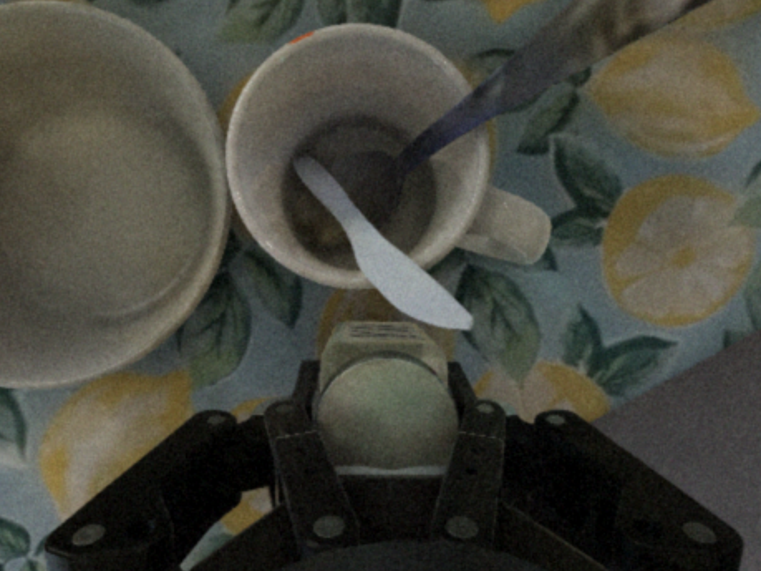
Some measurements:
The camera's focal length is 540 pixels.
(1) What's the approach-axis offset to the bowl seen at (x=72, y=175) from the fingertips?
Solution: 7.0 cm
(2) To center the gripper on the bowl seen at (x=72, y=175), go left or right?
Solution: left
